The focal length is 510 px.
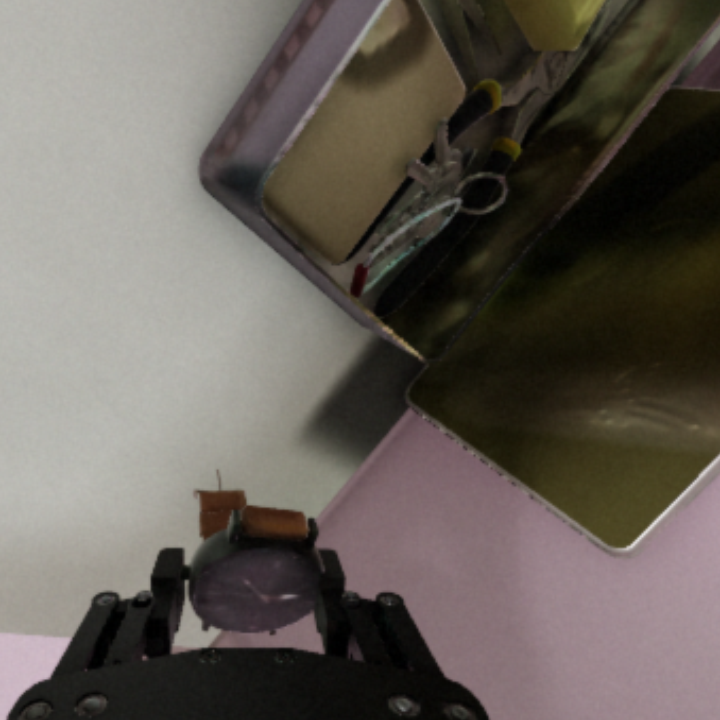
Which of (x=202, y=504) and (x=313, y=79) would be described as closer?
(x=313, y=79)

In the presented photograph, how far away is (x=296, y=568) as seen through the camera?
0.142 metres

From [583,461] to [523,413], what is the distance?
0.123 feet

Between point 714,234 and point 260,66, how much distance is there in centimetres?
23.3

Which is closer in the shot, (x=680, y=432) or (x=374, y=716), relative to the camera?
(x=374, y=716)

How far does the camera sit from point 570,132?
289mm

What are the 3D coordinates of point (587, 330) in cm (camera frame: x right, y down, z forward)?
(10.9, -1.1, 30.6)

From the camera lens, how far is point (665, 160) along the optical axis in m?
0.330

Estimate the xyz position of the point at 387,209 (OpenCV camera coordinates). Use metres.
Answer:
(0.006, -0.065, 0.246)

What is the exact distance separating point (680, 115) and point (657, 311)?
0.382 ft

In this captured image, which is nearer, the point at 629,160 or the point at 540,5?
the point at 540,5

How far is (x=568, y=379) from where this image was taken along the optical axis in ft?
0.982

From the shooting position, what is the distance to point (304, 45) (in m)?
0.182

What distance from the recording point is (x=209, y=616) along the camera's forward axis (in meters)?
0.144

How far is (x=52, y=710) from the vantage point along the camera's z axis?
0.268 feet

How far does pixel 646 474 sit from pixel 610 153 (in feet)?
0.477

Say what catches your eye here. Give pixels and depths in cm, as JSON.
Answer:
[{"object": "brown strap watch", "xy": [238, 576], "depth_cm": 13.8}]

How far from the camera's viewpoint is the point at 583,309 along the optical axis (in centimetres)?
31.2
